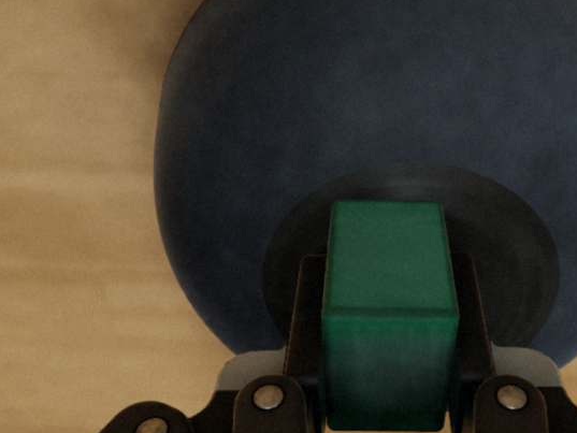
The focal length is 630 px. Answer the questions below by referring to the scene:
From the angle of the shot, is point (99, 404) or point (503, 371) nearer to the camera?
point (503, 371)

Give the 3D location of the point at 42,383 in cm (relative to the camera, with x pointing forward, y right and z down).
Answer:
(30.9, -11.2, 7.7)

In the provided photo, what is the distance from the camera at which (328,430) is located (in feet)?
1.01

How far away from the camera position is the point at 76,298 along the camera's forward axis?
27.5 centimetres

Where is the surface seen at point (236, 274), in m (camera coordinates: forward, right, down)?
(0.174, -0.013, 0.016)

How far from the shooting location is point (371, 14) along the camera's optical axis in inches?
5.70

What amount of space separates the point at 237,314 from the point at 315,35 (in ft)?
0.26

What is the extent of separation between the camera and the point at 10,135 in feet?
0.77

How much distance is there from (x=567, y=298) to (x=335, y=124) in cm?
7.9

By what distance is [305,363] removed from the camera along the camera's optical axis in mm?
117

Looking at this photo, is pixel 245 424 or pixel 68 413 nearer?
pixel 245 424

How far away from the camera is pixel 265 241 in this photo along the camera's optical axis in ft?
0.54

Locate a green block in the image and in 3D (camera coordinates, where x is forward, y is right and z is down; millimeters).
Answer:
(381,365), at (122, 18, 29)

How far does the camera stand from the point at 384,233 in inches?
5.28

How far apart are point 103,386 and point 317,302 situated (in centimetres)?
20.7

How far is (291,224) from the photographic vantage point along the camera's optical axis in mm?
160

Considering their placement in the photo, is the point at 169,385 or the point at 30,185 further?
the point at 169,385

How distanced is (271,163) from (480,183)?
0.05m
